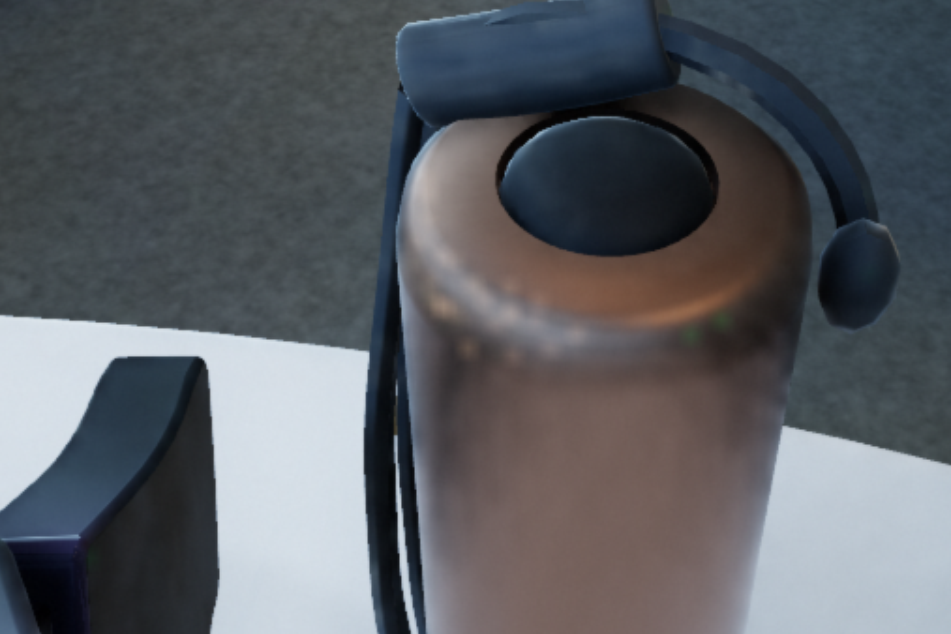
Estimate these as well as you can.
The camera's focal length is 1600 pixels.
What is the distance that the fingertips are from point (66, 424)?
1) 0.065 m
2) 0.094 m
2)

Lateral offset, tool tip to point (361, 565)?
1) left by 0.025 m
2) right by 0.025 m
1)

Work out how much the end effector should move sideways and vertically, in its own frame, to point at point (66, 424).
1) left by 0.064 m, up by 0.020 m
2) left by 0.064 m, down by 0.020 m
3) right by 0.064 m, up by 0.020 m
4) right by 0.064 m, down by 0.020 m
2)

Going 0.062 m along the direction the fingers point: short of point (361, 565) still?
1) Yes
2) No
2)

